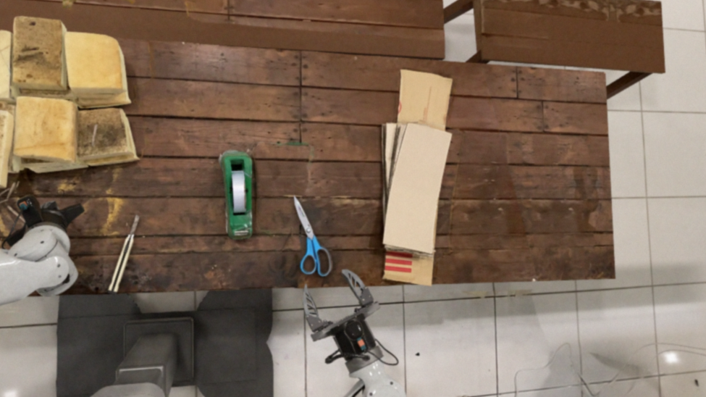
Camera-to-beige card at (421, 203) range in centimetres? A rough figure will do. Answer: Somewhere near 143 cm.
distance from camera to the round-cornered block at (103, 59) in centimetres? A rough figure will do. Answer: 118 cm.
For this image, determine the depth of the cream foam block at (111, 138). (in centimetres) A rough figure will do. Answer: Estimated at 122 cm.
